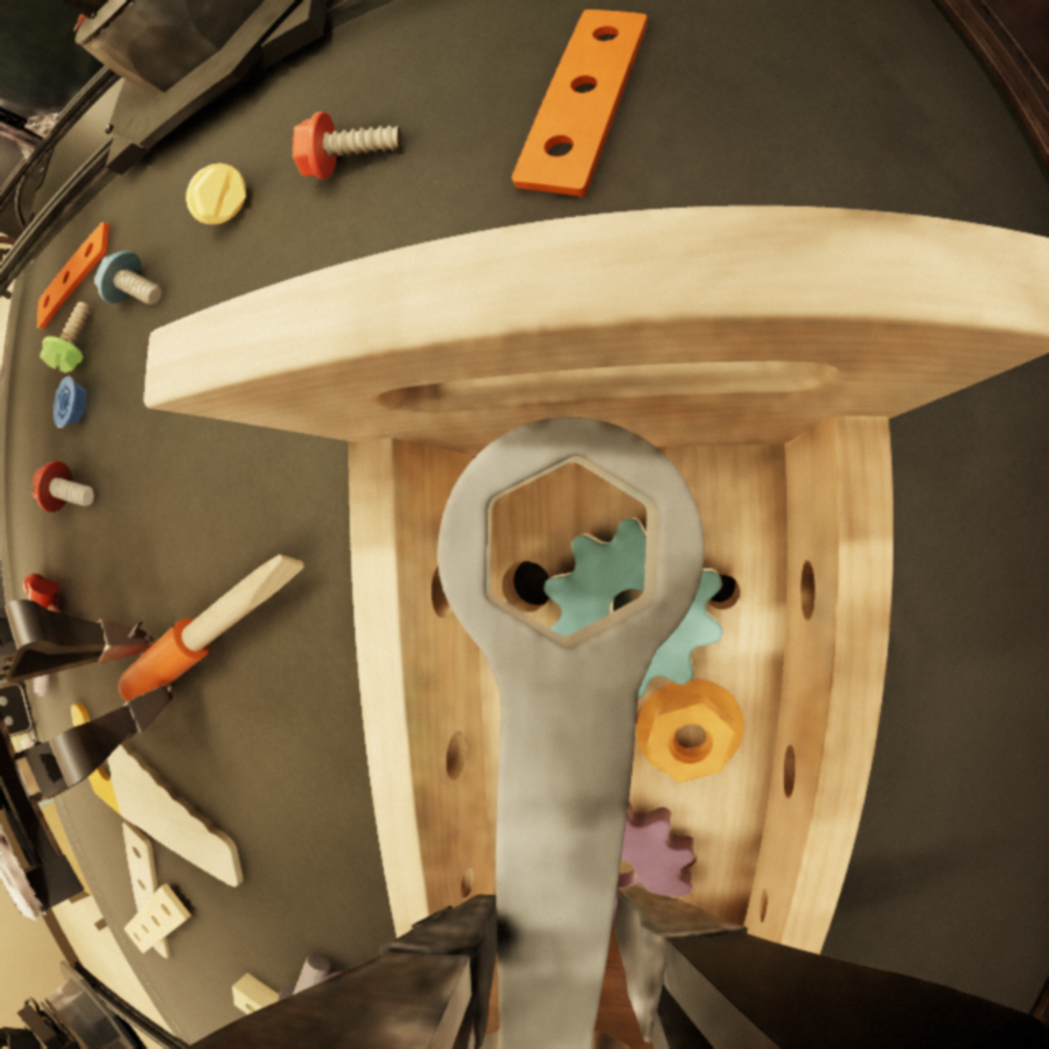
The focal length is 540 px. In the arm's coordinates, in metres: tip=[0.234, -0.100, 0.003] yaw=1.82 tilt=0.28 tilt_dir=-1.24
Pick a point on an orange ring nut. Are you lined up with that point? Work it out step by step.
Orange ring nut: at (665, 717)
Where the gripper would land: (609, 751)
Offset right in the image: about 0.016 m
Offset up in the image: about 0.011 m
Image right, in the arm's axes = (cos(yaw), sin(yaw)) = (cos(1.82), sin(1.82)) = (-0.247, 0.969)
Image up, in the arm's axes = (-sin(yaw), cos(yaw)) = (-0.969, -0.247)
Move = offset right * image right + offset up * image up = 0.016 * (-0.247, 0.969) + 0.011 * (-0.969, -0.247) = (-0.015, 0.013) m
New position = tip + move = (0.234, -0.100) + (-0.015, 0.013) = (0.219, -0.087) m
Distance to move = sqrt((-0.015)^2 + 0.013^2) = 0.01985 m
Lined up (within 0.02 m)? 0.01985 < 0.02, so yes
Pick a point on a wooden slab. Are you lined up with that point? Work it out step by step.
Wooden slab: at (149, 930)
Where the gripper would land: (609, 751)
Offset right in the image: about -0.335 m
Offset up in the image: about -0.255 m
Image right, in the arm's axes = (cos(yaw), sin(yaw)) = (cos(1.82), sin(1.82)) = (-0.247, 0.969)
Image up, in the arm's axes = (-sin(yaw), cos(yaw)) = (-0.969, -0.247)
Move = offset right * image right + offset up * image up = -0.335 * (-0.247, 0.969) + (-0.255) * (-0.969, -0.247) = (0.330, -0.262) m
New position = tip + move = (0.234, -0.100) + (0.330, -0.262) = (0.564, -0.362) m
Distance to move = sqrt(0.330^2 + (-0.262)^2) = 0.421 m
Lined up (within 0.02 m)? 0.421 >= 0.02, so no
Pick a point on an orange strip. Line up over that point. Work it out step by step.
Orange strip: at (603, 66)
Where the gripper would land: (609, 751)
Offset right in the image: about 0.000 m
Offset up in the image: about 0.257 m
Image right, in the arm's axes = (cos(yaw), sin(yaw)) = (cos(1.82), sin(1.82)) = (-0.247, 0.969)
Image up, in the arm's axes = (-sin(yaw), cos(yaw)) = (-0.969, -0.247)
Move = offset right * image right + offset up * image up = 0.000 * (-0.247, 0.969) + 0.257 * (-0.969, -0.247) = (-0.249, -0.063) m
New position = tip + move = (0.234, -0.100) + (-0.249, -0.063) = (-0.015, -0.163) m
Distance to move = sqrt((-0.249)^2 + (-0.063)^2) = 0.257 m
Lined up already (within 0.02 m)? 0.257 >= 0.02, so no
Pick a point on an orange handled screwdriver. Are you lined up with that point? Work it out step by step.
Orange handled screwdriver: at (175, 644)
Where the gripper would land: (609, 751)
Offset right in the image: about -0.183 m
Offset up in the image: about 0.014 m
Image right, in the arm's axes = (cos(yaw), sin(yaw)) = (cos(1.82), sin(1.82)) = (-0.247, 0.969)
Image up, in the arm's axes = (-sin(yaw), cos(yaw)) = (-0.969, -0.247)
Move = offset right * image right + offset up * image up = -0.183 * (-0.247, 0.969) + 0.014 * (-0.969, -0.247) = (0.032, -0.181) m
New position = tip + move = (0.234, -0.100) + (0.032, -0.181) = (0.266, -0.281) m
Distance to move = sqrt(0.032^2 + (-0.181)^2) = 0.184 m
Lined up (within 0.02 m)? 0.184 >= 0.02, so no
